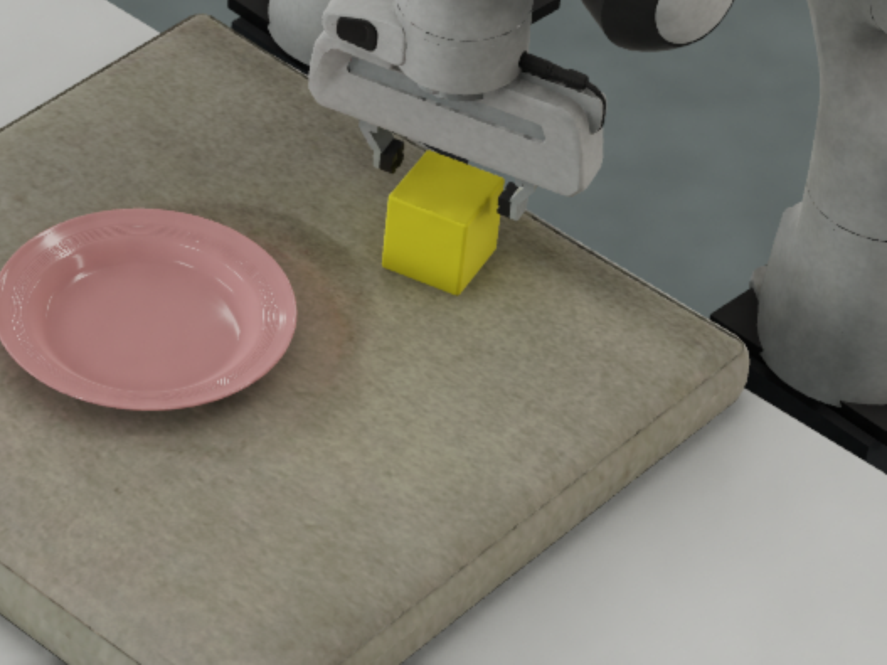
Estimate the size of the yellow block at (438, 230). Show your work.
Real span ≈ 8.4 cm
Edges: (420, 280), (464, 163)
Span in the image = √((464 − 420)² + (280 − 163)²) = 125 px
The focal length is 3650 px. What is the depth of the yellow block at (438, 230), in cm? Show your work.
Distance from the camera = focal length × real span / span in the image = 3650 × 8.4 / 125 = 245.3 cm
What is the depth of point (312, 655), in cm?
219.0
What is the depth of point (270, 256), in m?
2.434
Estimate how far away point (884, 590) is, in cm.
232.5
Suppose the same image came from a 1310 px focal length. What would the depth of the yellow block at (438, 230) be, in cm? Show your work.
Distance from the camera = focal length × real span / span in the image = 1310 × 8.4 / 125 = 88.0 cm
